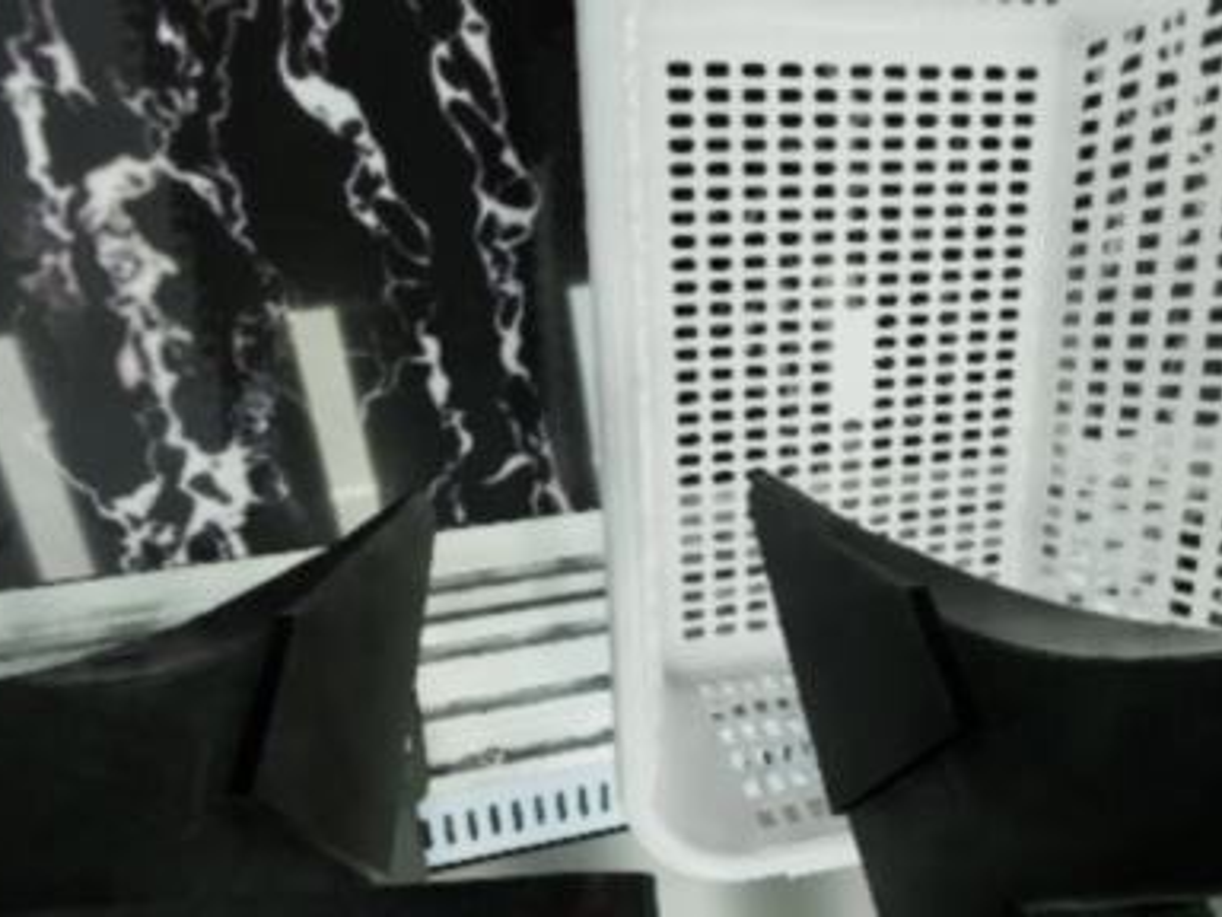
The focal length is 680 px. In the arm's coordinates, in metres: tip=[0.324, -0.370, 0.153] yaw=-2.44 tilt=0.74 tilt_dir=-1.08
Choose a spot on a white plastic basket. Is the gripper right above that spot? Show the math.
White plastic basket: at (625, 173)
Spot straight below the gripper: (533, 390)
Error right in the image ≈ 0.022 m
Error up in the image ≈ 0.069 m
Image right, in the arm's axes = (cos(yaw), sin(yaw)) = (cos(-2.44), sin(-2.44)) = (-0.764, -0.645)
Image up, in the arm's axes = (-sin(yaw), cos(yaw)) = (0.645, -0.764)
Move = error right * image right + error up * image up = 0.022 * (-0.764, -0.645) + 0.069 * (0.645, -0.764) = (0.028, -0.067) m
Goal = tip + move = (0.324, -0.370) + (0.028, -0.067) = (0.352, -0.437) m
Length of the move = sqrt(0.028^2 + (-0.067)^2) = 0.073 m
Lined up (within 0.02 m)? 0.073 >= 0.02, so no
